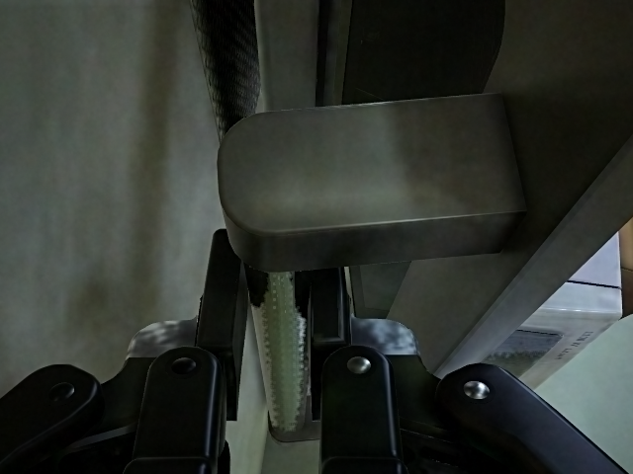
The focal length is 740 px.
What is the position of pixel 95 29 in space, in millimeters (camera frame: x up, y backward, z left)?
(61, -216, 65)

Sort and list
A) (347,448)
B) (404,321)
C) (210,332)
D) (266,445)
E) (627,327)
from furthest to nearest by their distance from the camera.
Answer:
(627,327) → (266,445) → (404,321) → (210,332) → (347,448)

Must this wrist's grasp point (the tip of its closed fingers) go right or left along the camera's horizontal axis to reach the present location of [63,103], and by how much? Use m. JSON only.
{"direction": "left", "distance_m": 0.061}

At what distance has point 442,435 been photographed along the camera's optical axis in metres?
0.117

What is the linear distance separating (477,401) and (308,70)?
29.6 centimetres

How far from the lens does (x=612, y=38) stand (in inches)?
3.04

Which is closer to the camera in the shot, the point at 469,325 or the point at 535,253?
the point at 535,253

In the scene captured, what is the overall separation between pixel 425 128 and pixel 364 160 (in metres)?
0.011

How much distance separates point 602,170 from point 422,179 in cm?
3.1

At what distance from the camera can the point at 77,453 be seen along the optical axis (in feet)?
0.376

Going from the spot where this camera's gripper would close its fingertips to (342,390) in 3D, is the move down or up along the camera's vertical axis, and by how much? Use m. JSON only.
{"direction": "down", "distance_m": 0.018}

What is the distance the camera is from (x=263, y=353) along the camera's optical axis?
19.8cm

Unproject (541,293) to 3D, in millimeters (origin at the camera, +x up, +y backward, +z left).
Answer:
(-10, -125, -38)

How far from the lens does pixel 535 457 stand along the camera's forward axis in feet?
0.349

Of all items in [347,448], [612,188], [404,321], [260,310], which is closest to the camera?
[612,188]

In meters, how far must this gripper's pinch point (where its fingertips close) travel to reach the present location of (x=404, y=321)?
0.065

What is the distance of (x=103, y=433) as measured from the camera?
0.115m

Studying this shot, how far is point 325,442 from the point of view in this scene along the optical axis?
0.356 ft

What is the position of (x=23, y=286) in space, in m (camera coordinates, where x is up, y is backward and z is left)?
(-0.013, -0.189, 0.076)

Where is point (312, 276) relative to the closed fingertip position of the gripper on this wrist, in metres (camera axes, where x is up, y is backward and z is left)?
(-0.001, 0.025, -0.008)

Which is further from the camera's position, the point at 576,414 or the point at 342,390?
the point at 576,414

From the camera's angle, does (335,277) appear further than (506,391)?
Yes

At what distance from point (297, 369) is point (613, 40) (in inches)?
5.87

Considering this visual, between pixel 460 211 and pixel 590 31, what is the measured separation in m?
0.033

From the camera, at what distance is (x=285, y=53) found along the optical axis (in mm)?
375

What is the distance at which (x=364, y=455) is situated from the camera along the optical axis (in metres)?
0.106

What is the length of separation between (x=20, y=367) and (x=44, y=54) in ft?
0.268
